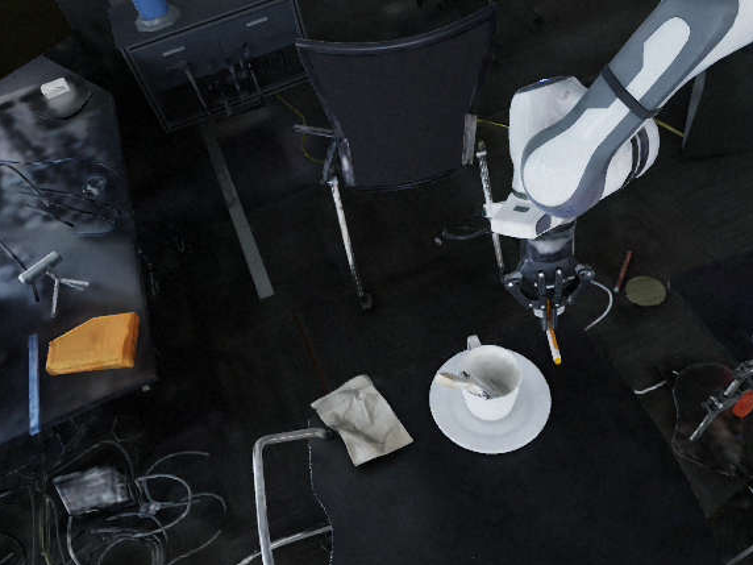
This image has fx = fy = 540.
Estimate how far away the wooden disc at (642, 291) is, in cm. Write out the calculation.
Physical span ≈ 12.4 cm
Edges: (625, 291), (665, 291)
Span in the image = 665 − 625 = 40 px
Depth = focal length × physical span / span in the image = 540 × 12.4 / 40 = 167.4 cm
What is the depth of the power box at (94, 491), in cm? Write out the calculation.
Physical span ≈ 14.2 cm
Edges: (88, 468), (101, 516)
Span in the image = √((101 − 88)² + (516 − 468)²) = 50 px
Depth = focal length × physical span / span in the image = 540 × 14.2 / 50 = 153.4 cm
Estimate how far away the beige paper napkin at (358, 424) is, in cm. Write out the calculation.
Physical span ≈ 9.4 cm
Edges: (341, 437), (388, 403)
Span in the image = √((388 − 341)² + (437 − 403)²) = 58 px
Depth = focal length × physical span / span in the image = 540 × 9.4 / 58 = 87.5 cm
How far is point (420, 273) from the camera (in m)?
1.987
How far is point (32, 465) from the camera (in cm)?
175.0
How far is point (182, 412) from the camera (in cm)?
178.3
